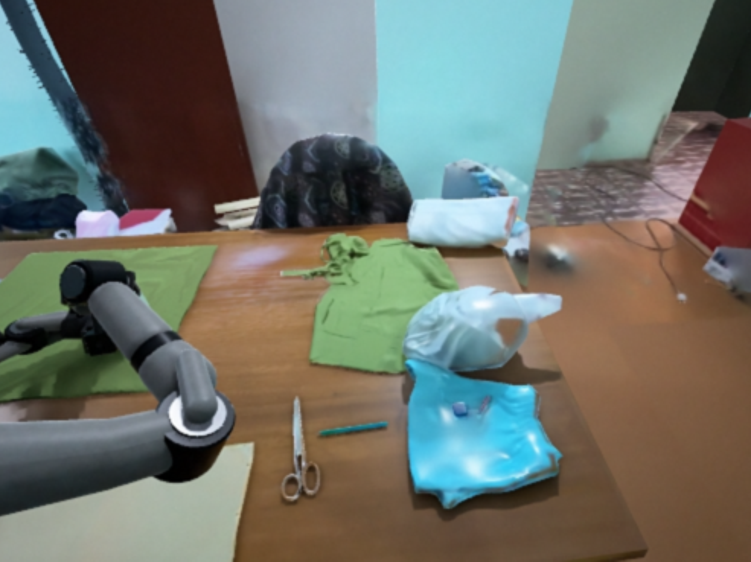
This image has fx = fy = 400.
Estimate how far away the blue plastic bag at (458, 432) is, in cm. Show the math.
Physical span ≈ 23.9 cm
Edges: (408, 434), (543, 430)
Span in pixels = √((543 - 408)² + (434 - 430)²) = 135 px
Depth = focal length × physical span / span in pixels = 400 × 23.9 / 135 = 70.8 cm
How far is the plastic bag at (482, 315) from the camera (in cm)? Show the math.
Physical span ≈ 17.0 cm
Edges: (476, 370), (486, 286)
Span in pixels = √((486 - 476)² + (370 - 286)²) = 85 px
Depth = focal length × physical span / span in pixels = 400 × 17.0 / 85 = 80.0 cm
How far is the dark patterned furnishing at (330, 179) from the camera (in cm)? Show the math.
Physical span ≈ 41.8 cm
Edges: (266, 182), (401, 176)
Span in pixels = √((401 - 266)² + (182 - 176)²) = 135 px
Depth = focal length × physical span / span in pixels = 400 × 41.8 / 135 = 123.9 cm
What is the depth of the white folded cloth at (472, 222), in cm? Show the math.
Physical span ≈ 31.4 cm
Edges: (408, 222), (514, 222)
Span in pixels = 514 - 408 = 106 px
Depth = focal length × physical span / span in pixels = 400 × 31.4 / 106 = 118.5 cm
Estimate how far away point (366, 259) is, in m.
1.116
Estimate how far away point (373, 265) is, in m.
1.095
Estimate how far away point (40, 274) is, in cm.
104.3
